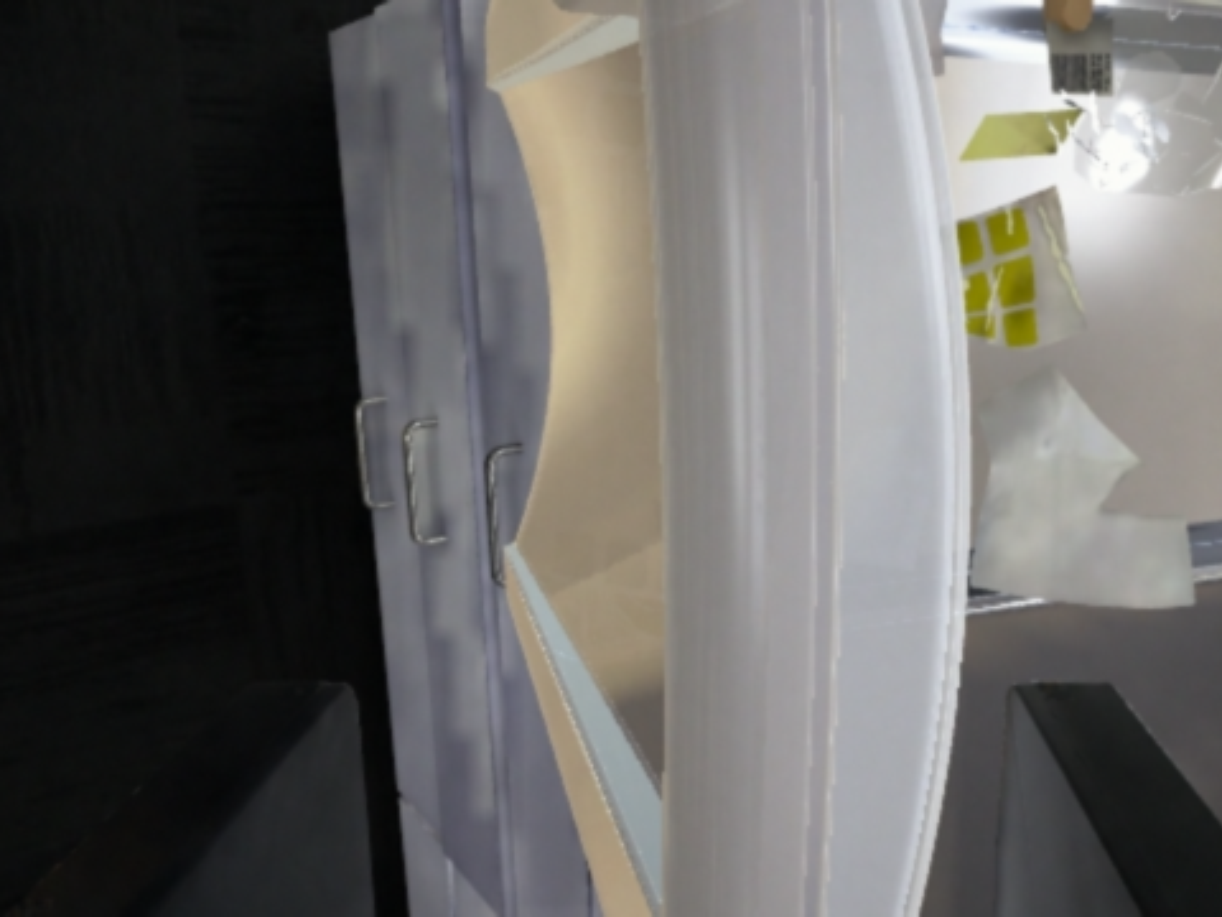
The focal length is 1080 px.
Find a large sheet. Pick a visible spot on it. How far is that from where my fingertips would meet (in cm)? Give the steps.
Where the fingertips would meet: pixel (687, 793), depth ≈ 7.9 cm
Large sheet: pixel (1019, 536), depth ≈ 43.0 cm
Ahead = object depth - fingertip depth = 43.0 - 7.9 = 35.1 cm
Right of the fingertips ≈ 11.3 cm
Down from the fingertips ≈ 0.6 cm
Straight-line distance = sqrt(ahead^2 + right^2 + down^2) = sqrt(35.1^2 + 11.3^2 + 0.6^2) = 36.9 cm
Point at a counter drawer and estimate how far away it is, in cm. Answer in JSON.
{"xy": [456, 696], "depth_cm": 94.3}
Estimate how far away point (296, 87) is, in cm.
107.9
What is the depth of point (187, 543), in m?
1.084
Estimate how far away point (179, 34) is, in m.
1.007
